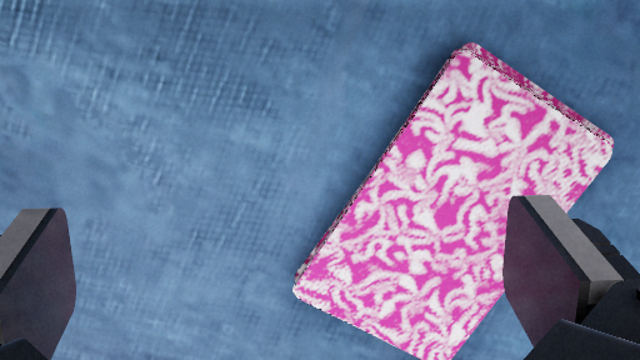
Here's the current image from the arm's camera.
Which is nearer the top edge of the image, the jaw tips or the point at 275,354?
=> The jaw tips.
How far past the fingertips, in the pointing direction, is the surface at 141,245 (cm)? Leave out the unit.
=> 6.8
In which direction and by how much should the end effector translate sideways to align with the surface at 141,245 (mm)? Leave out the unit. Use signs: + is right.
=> -44
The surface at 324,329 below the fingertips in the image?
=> Yep.
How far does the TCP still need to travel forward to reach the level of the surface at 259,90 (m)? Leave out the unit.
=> 0.068
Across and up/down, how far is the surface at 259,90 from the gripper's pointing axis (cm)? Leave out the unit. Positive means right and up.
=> -0.8, 1.2
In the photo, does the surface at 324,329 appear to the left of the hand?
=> Nope.
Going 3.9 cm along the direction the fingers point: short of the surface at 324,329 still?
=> Yep.
